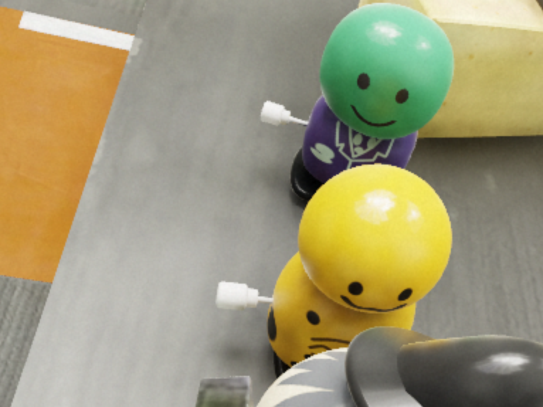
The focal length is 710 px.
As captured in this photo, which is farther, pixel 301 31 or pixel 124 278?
pixel 301 31

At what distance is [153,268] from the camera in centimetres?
18.4

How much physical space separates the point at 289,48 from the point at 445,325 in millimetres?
120

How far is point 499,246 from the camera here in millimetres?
214

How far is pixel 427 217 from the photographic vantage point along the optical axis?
133 millimetres

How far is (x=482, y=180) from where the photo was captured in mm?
232

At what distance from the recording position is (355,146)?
7.50 inches

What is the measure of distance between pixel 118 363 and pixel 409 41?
4.01 inches

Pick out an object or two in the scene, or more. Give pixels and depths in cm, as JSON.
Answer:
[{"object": "yellow wind-up toy", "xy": [357, 220], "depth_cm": 13.1}, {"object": "green-headed toy figurine", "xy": [366, 94], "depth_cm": 17.3}]

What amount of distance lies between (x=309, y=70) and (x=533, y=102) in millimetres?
79

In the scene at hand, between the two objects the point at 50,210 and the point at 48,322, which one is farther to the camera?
the point at 50,210

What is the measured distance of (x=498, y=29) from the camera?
20.9 cm

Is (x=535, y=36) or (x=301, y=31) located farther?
(x=301, y=31)

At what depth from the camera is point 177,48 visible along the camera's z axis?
0.25 m

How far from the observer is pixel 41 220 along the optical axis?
110.6 centimetres

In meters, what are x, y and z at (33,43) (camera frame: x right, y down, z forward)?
(-0.452, -0.304, 1.373)

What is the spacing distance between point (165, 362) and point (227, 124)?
3.39 inches

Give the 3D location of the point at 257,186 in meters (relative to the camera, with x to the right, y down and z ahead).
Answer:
(-0.004, -0.005, 0.210)
